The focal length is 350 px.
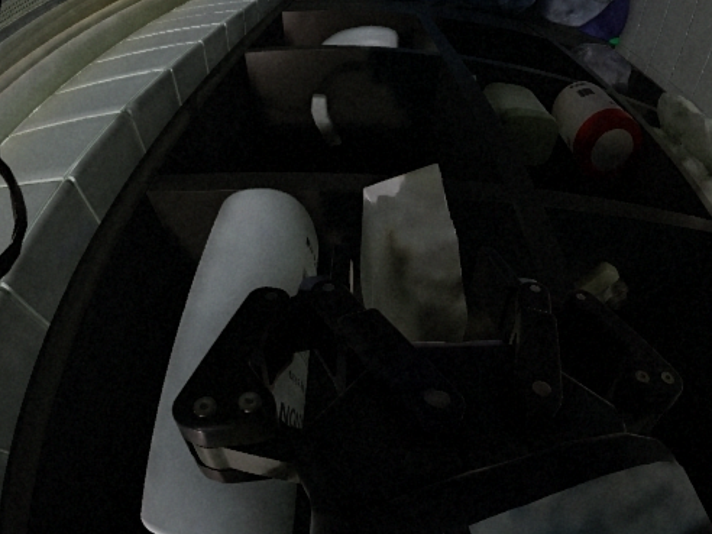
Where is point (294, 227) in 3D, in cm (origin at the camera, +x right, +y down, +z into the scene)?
(-3.3, -2.1, 18.4)

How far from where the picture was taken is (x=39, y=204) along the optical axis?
0.132 metres

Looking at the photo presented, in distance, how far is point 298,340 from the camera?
0.112 metres

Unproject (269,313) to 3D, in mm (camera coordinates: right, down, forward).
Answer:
(-25, 14, 100)

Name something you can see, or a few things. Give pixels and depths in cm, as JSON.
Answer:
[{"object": "purple cloth", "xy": [611, 22], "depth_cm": 50.5}, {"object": "white cloth", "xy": [693, 138], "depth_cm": 24.9}]

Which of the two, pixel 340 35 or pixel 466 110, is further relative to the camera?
pixel 340 35

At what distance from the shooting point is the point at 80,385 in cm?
13.2

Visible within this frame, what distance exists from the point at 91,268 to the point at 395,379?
178mm

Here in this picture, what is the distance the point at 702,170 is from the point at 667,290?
14.3 centimetres

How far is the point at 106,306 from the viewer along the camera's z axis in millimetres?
158

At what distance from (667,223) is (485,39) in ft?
1.597

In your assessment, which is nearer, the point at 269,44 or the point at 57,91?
the point at 57,91

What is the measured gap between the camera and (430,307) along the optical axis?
134mm

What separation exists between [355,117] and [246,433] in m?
0.420

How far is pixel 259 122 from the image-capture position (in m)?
0.423

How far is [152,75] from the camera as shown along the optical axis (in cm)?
22.4

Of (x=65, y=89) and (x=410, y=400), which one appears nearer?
(x=410, y=400)

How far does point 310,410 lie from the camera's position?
0.306 meters
